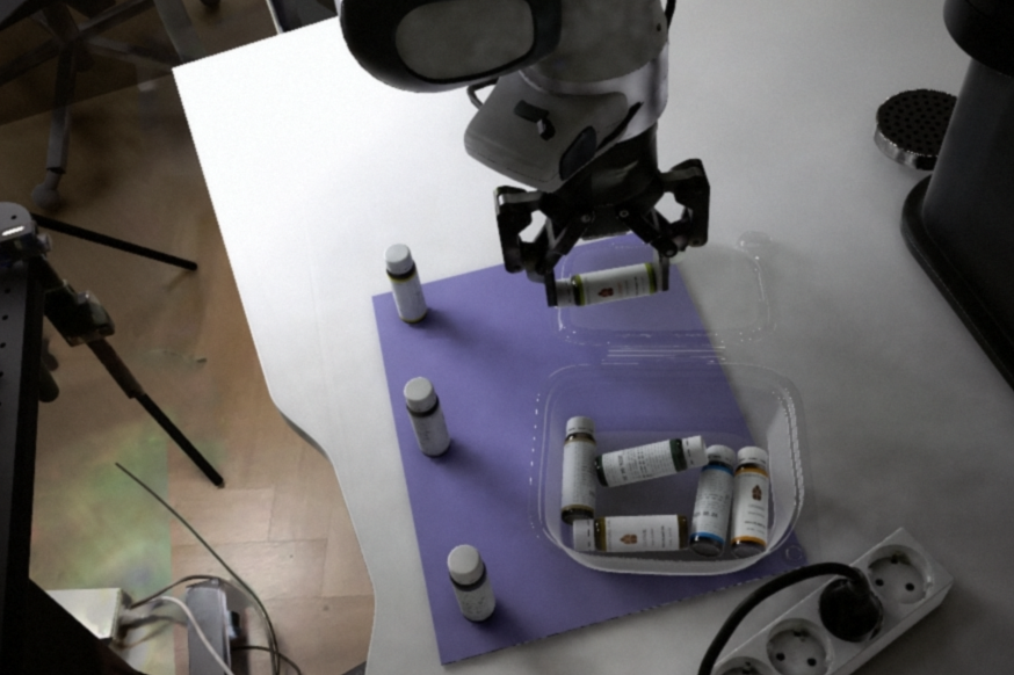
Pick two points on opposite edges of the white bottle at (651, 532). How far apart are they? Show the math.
True size ≈ 6.3 cm
Endpoints: (594, 534), (687, 532)
Apparent size = √((687 − 594)² + (534 − 532)²) = 93 px
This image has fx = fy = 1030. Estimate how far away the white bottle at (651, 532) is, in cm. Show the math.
Distance = focal length × true size / apparent size = 1030 × 6.3 / 93 = 69.8 cm
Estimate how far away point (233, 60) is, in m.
1.097
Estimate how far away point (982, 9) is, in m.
0.673
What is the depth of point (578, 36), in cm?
54.0
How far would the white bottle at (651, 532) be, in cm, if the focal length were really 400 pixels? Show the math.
Distance = focal length × true size / apparent size = 400 × 6.3 / 93 = 27.1 cm
